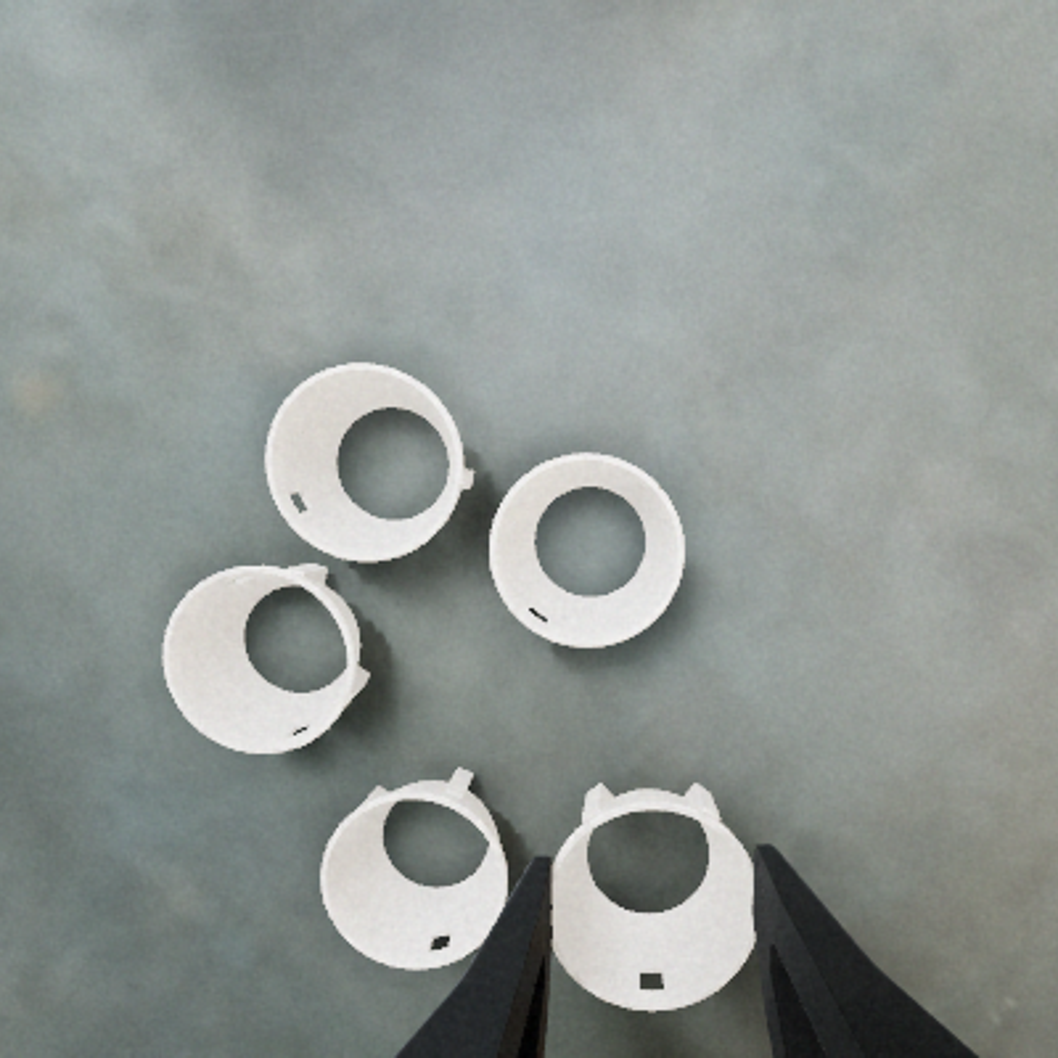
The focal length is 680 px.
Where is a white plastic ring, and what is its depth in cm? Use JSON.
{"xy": [617, 940], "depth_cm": 13.2}
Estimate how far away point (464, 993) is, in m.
0.083
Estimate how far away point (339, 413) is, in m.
0.145
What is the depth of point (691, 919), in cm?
13.5
